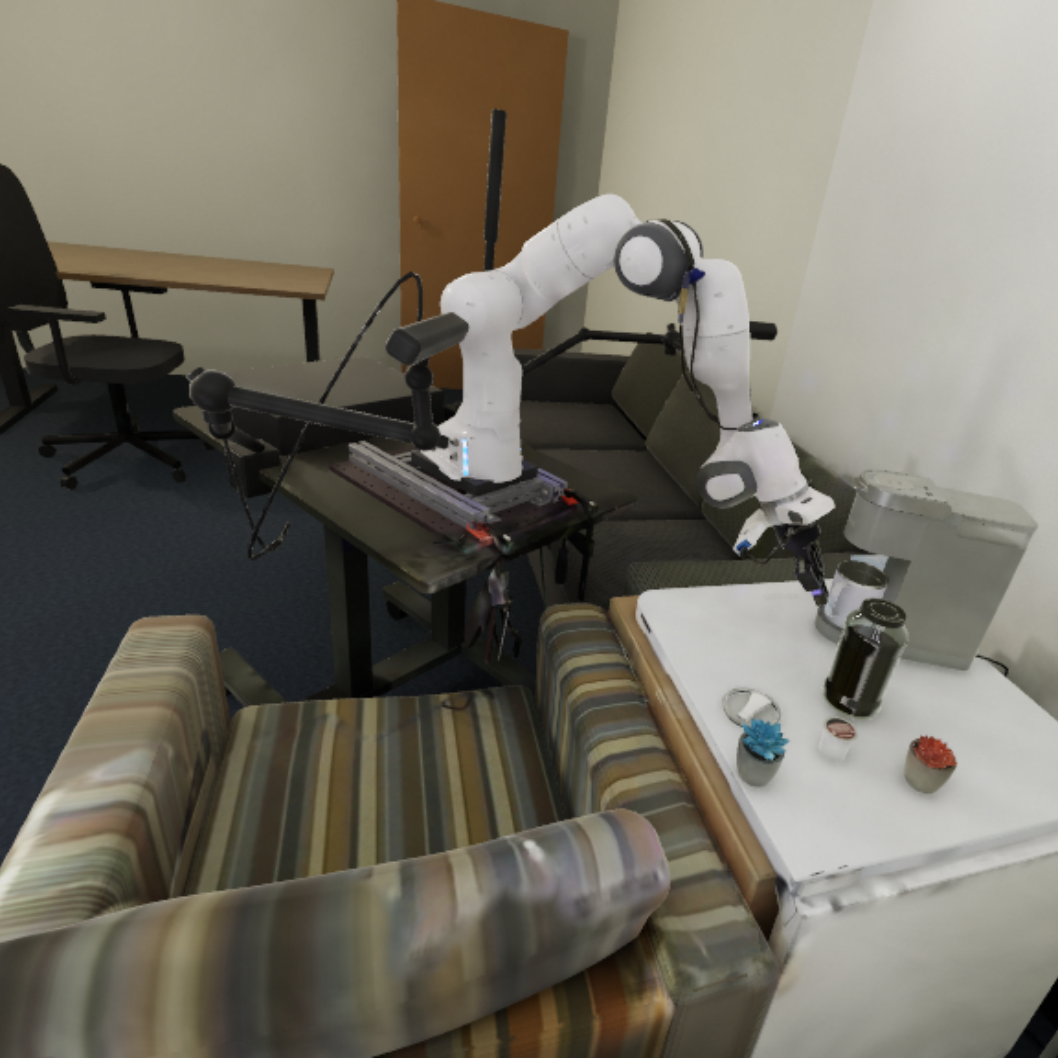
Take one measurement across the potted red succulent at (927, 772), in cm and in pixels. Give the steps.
Real size ≈ 7.5 cm
Endpoints: (921, 791), (938, 739)
Size in the image = √((938 - 921)² + (791 - 739)²) = 55 px
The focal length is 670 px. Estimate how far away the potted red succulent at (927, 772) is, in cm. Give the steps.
Distance from the camera = focal length × real size / size in the image = 670 × 7.5 / 55 = 91.4 cm
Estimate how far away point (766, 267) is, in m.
2.36
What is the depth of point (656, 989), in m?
0.71
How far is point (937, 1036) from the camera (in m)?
1.07
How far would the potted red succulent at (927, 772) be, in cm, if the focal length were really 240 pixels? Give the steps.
Distance from the camera = focal length × real size / size in the image = 240 × 7.5 / 55 = 32.7 cm
